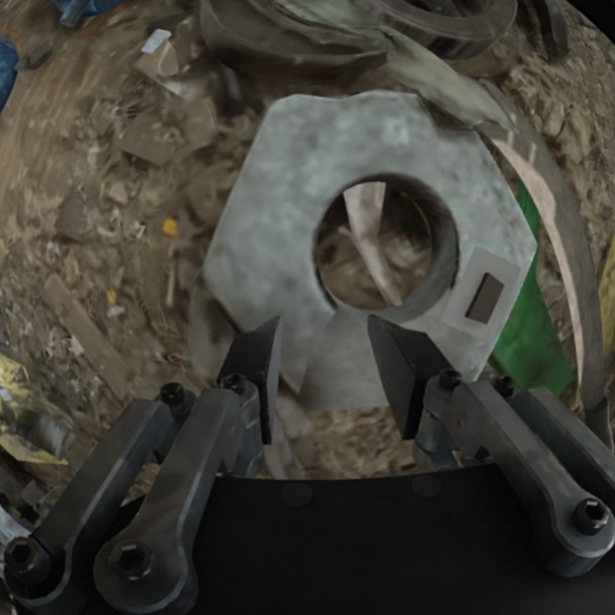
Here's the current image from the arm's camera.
Operator: Depth of the spot at (311, 557) from the viewer?
Robot: approx. 3.2cm
Operator: I want to know how far the spot at (432, 198) is from the camera.
Robot: approx. 15.5cm
Operator: From where this photo was taken, how far away is the spot at (231, 234)?
Robot: approx. 14.7cm
Operator: How far off is the dark curved scrap near (298, 58) from whoever took this picture?
Robot: approx. 13.7cm
Operator: Distance of the long curved strip near (545, 196) from the lens?
Robot: approx. 17.2cm
Operator: depth from camera for the spot at (451, 185)
Robot: approx. 14.4cm
Operator: At what distance from the camera does the dark rectangular block near (482, 304) appear?
Robot: approx. 15.3cm
Operator: I want to know how far the spot at (484, 358) is from the camera.
Robot: approx. 16.4cm
